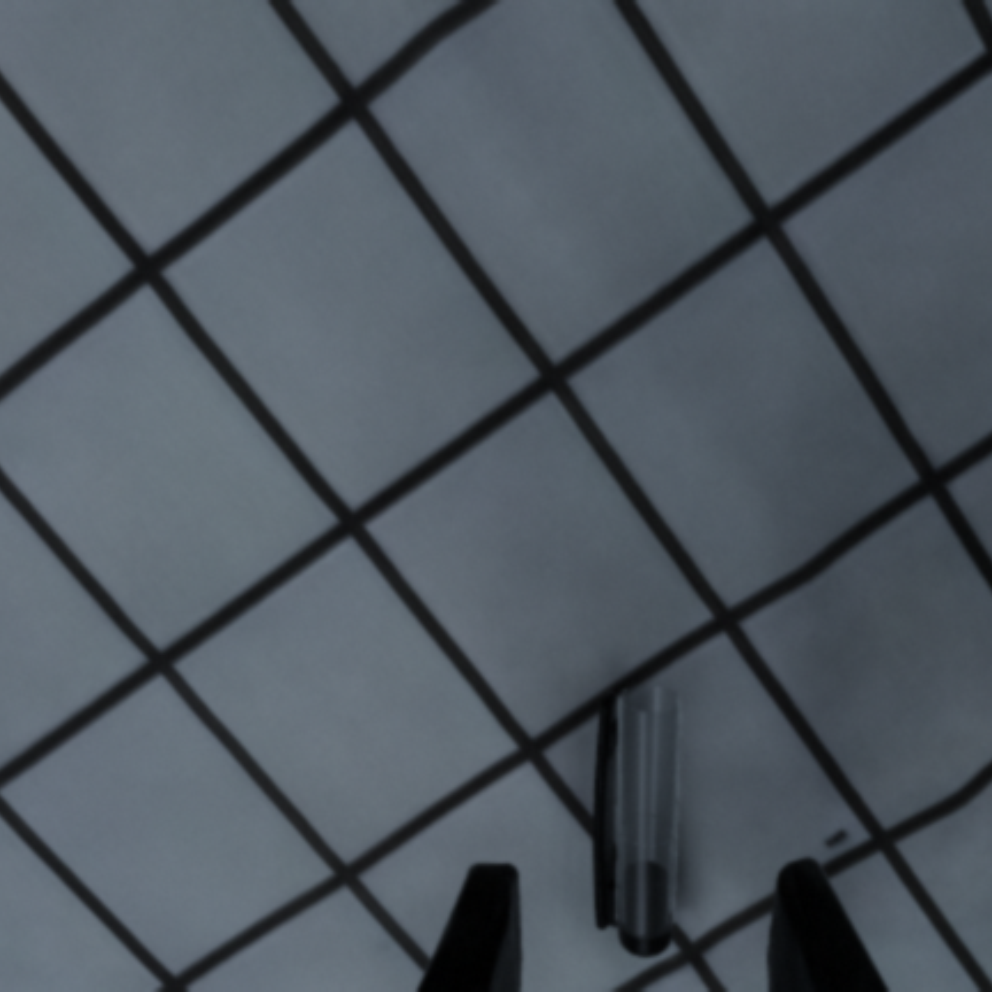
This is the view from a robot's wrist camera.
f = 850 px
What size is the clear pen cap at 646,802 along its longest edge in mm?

43

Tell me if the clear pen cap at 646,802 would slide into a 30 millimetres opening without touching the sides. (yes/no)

Yes.

